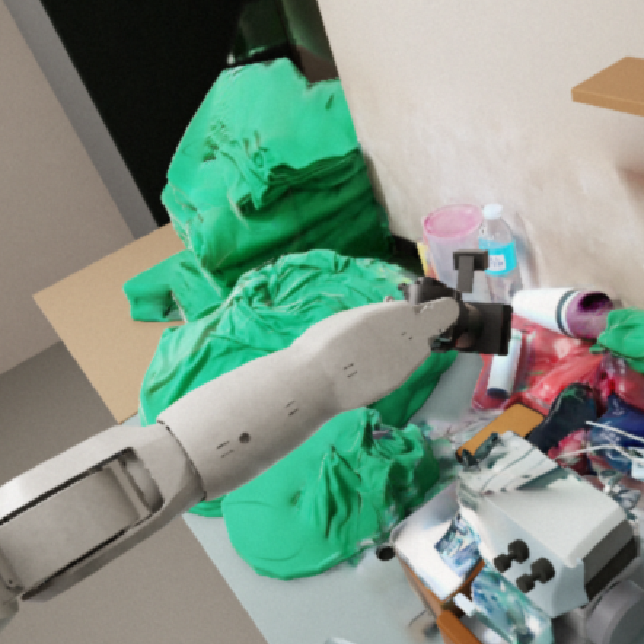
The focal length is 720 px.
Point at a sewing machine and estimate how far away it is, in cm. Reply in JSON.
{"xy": [566, 568], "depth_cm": 69.1}
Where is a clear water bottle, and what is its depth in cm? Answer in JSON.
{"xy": [503, 287], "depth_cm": 120.5}
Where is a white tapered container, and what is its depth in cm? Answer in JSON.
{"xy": [529, 302], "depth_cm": 115.8}
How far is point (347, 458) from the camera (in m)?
1.008
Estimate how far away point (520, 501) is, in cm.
74.1
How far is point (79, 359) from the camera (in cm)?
151.9
